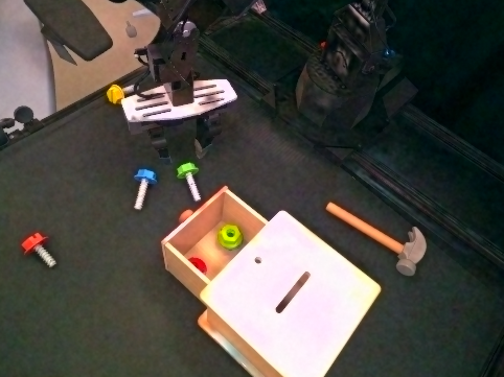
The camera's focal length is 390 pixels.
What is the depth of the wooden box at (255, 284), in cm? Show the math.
Real size ~ 22.9 cm
Opposite edges: (179, 225), (340, 351)
Apparent size = sqrt((340 - 179)**2 + (351 - 225)**2) = 204 px
Distance = focal length * real size / apparent size = 390 * 22.9 / 204 = 43.8 cm
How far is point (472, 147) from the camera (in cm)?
72.1
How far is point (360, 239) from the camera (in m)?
0.606
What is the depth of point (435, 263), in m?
0.596
